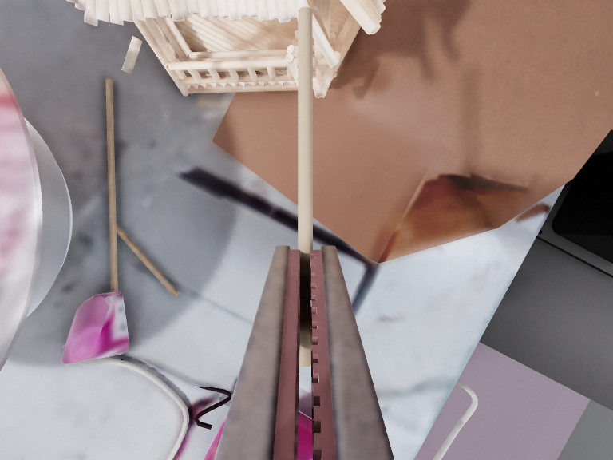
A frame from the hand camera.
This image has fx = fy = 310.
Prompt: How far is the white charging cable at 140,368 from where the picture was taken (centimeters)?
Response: 24.1 cm

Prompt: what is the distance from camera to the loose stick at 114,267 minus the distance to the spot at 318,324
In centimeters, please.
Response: 16.8 cm

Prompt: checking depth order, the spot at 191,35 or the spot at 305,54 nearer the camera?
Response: the spot at 305,54

